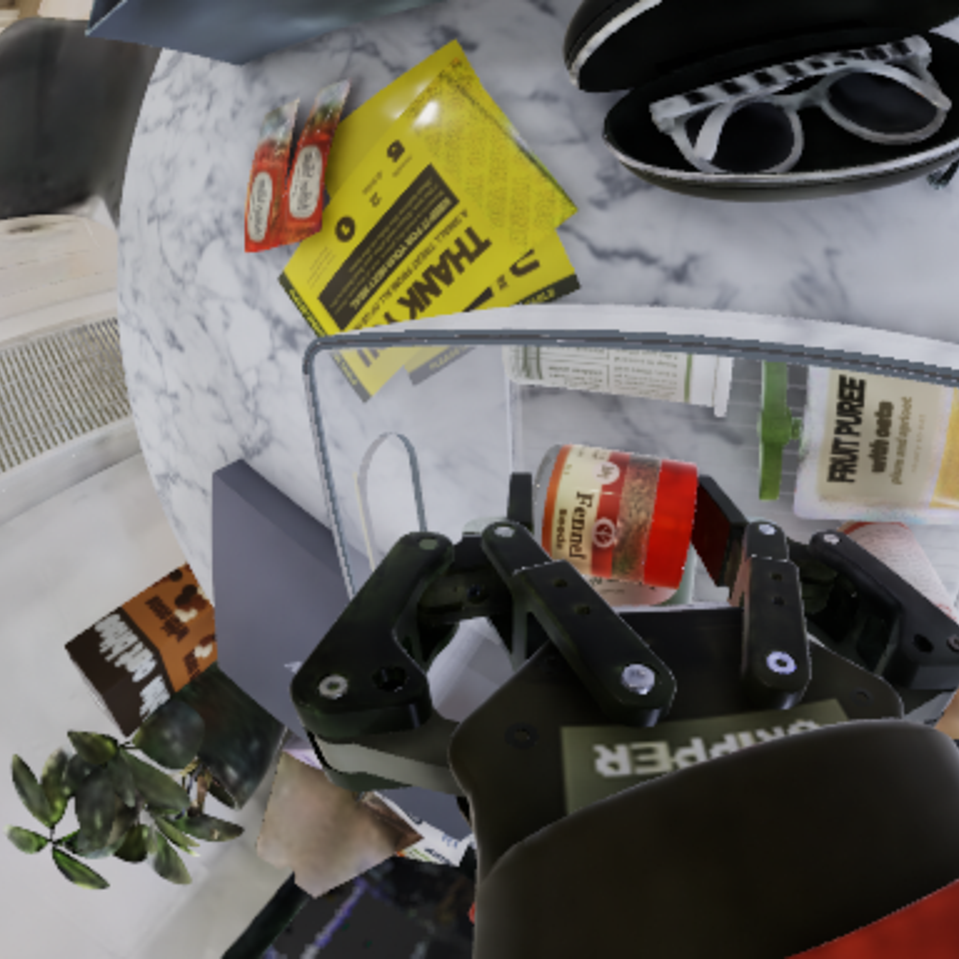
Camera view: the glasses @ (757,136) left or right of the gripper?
right
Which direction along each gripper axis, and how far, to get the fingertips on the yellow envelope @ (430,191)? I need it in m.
0.073 meters left, 0.115 meters up, 0.088 meters forward
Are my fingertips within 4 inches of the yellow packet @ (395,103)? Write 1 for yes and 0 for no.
0
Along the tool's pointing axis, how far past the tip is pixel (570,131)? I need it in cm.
6.8 centimeters
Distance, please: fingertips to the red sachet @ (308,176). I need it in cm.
22.6 centimeters
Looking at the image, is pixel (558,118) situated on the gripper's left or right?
left
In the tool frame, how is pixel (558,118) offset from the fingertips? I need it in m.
0.015 meters left, 0.145 meters up, 0.070 meters forward
